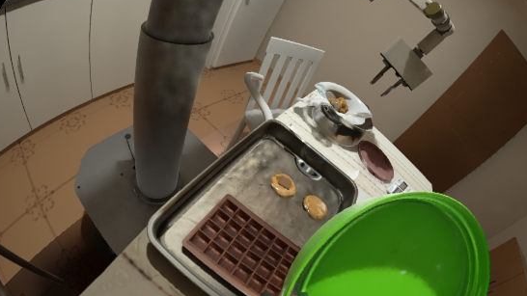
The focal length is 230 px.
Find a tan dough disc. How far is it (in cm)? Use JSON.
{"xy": [282, 187], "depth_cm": 49.2}
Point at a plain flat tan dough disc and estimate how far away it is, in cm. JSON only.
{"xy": [311, 207], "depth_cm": 49.9}
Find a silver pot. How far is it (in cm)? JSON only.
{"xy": [321, 106], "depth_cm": 63.7}
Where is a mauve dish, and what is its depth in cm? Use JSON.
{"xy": [381, 173], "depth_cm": 76.4}
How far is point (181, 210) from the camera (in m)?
0.364
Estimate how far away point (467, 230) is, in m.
0.078
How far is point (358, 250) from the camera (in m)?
0.086
